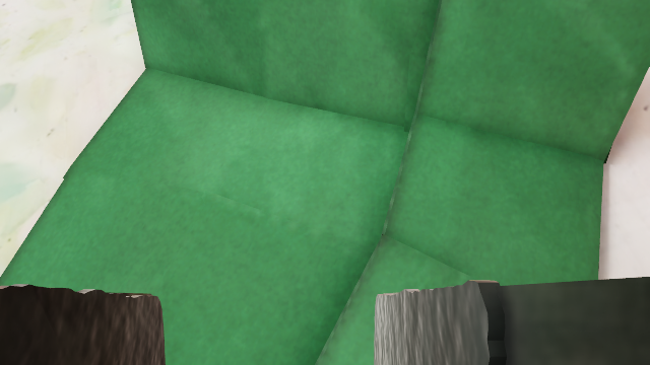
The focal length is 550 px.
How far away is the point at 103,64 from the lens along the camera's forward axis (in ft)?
1.005

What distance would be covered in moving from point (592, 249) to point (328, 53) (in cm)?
13.4

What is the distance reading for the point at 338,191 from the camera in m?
0.236

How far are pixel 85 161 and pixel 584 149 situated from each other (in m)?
0.222

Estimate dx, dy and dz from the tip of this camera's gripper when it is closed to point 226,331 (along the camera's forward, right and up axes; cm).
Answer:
(12.9, -2.9, -3.3)

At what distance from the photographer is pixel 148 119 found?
271 millimetres

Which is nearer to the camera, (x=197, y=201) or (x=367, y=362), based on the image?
(x=367, y=362)

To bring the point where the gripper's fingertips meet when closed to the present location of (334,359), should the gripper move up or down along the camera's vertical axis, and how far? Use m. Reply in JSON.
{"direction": "down", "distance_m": 0.036}

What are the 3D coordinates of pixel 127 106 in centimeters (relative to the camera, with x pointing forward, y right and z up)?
(27.7, -10.0, 3.8)

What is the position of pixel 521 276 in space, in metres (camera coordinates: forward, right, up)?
(0.201, 0.072, -0.034)

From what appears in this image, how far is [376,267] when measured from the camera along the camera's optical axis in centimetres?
19.8

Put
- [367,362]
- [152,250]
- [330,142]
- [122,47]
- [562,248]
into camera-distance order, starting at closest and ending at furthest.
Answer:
[367,362] → [562,248] → [152,250] → [330,142] → [122,47]

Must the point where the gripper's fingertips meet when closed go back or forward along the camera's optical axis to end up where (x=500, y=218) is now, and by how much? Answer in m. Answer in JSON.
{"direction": "forward", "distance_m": 0.133}

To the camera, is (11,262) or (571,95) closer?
(571,95)

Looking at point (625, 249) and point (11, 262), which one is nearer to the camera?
point (625, 249)

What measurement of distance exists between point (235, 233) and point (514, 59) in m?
0.131

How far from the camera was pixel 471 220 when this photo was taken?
21.2 centimetres

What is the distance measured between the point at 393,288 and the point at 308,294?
0.116 feet

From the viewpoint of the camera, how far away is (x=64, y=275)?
0.755ft

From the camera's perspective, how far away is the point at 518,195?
218mm

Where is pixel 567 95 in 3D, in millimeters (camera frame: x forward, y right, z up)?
(216, 95, 34)

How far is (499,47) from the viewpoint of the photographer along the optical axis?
8.35 inches

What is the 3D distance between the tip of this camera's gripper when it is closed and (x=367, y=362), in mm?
113

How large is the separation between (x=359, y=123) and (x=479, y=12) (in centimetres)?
7.5

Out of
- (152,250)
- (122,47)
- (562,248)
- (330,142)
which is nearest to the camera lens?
(562,248)

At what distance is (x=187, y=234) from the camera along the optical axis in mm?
230
